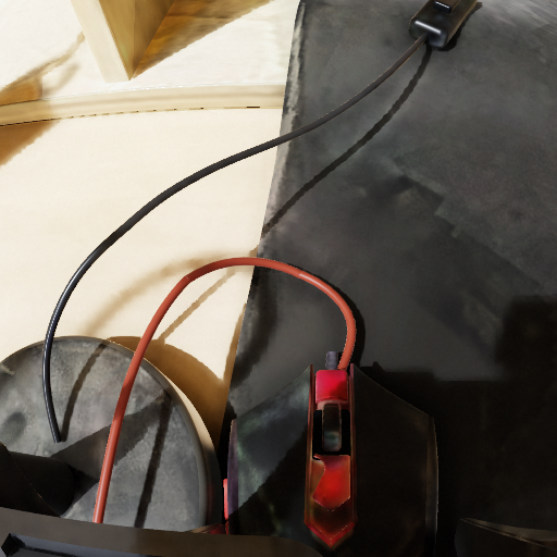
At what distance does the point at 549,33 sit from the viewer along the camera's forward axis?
226mm

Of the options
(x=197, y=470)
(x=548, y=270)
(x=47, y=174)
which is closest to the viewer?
(x=197, y=470)

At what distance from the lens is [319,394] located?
15.9 cm

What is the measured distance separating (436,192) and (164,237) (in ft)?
0.41

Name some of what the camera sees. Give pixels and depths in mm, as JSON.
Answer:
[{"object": "lamp cord switch", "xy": [430, 25], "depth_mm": 215}, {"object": "mouse cable", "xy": [109, 465], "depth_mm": 139}]

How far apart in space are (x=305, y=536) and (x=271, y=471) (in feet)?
0.08

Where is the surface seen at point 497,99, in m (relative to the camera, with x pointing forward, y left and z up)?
(0.218, -0.105, 0.089)

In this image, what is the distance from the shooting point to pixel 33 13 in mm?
336

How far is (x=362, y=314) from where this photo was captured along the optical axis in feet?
0.64

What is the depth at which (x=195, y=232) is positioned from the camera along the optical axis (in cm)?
22.8

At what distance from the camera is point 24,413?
17.1cm

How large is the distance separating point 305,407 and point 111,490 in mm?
72

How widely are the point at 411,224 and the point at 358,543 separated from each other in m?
0.14

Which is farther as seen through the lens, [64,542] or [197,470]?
[197,470]

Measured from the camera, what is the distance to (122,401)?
14.8cm

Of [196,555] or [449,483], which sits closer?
[196,555]

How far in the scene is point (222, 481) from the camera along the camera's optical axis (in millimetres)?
170

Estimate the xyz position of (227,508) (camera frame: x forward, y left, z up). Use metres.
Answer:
(0.141, 0.016, -0.070)
